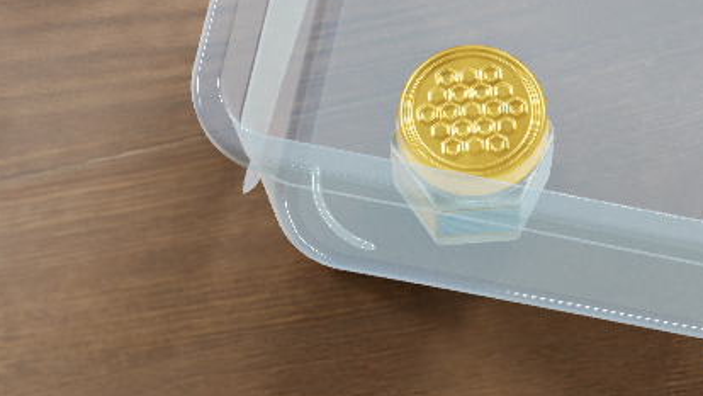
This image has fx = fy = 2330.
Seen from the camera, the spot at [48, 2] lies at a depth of six hundred eighty-one millimetres.
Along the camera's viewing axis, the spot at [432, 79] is six hundred nine millimetres out.
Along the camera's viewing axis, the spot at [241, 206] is six hundred fifty-six millimetres out.
